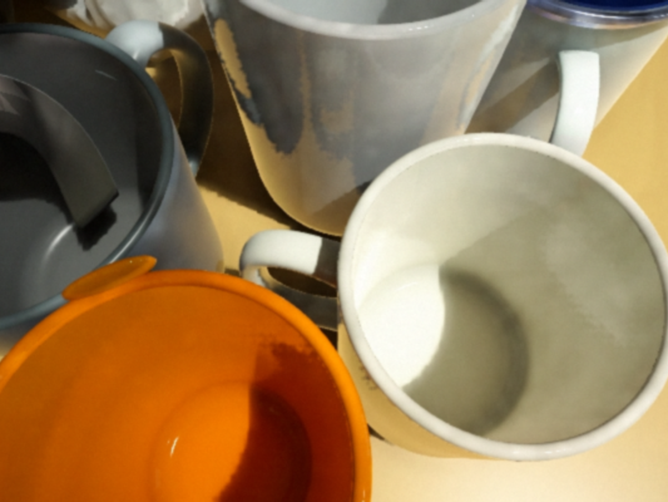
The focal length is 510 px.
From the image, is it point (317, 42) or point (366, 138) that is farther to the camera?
point (366, 138)

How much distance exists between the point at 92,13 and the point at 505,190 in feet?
0.663

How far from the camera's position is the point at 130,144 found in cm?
18.6

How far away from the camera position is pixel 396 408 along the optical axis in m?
0.108

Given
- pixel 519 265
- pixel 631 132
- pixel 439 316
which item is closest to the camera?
pixel 519 265

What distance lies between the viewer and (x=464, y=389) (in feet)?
0.635

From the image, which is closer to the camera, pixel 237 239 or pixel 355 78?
pixel 355 78

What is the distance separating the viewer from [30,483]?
12.3 cm

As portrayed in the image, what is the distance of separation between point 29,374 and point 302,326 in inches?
2.42

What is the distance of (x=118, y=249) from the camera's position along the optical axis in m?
0.119

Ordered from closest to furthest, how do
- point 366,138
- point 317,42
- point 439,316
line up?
point 317,42
point 366,138
point 439,316

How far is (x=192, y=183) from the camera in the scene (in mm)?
154

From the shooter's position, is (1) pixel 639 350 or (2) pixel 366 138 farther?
(2) pixel 366 138

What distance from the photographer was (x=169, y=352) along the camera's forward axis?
0.521 ft

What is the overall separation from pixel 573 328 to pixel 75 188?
160mm

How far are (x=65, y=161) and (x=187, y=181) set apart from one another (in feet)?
0.131

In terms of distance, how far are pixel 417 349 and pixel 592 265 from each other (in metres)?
0.077

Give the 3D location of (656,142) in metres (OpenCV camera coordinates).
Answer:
(0.154, -0.052, 0.241)

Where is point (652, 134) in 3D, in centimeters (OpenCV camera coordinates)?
(15.4, -5.6, 24.3)

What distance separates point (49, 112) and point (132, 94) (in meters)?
0.023

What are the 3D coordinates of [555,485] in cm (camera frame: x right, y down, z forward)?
(8.1, 8.6, 18.6)

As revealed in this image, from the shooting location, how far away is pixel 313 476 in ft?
0.571

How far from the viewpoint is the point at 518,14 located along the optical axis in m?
0.124
